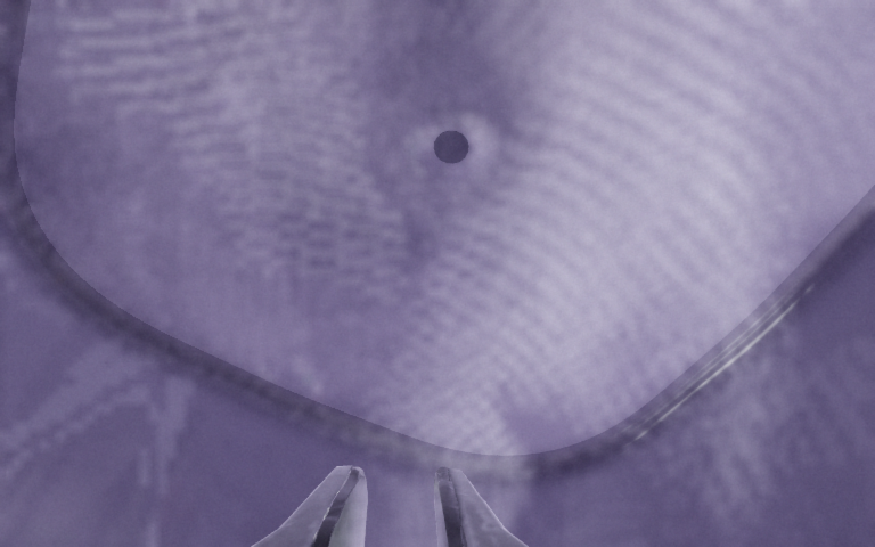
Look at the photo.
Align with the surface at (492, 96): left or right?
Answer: right
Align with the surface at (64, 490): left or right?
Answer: left
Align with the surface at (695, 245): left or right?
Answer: right
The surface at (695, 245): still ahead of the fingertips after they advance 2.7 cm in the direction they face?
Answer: yes
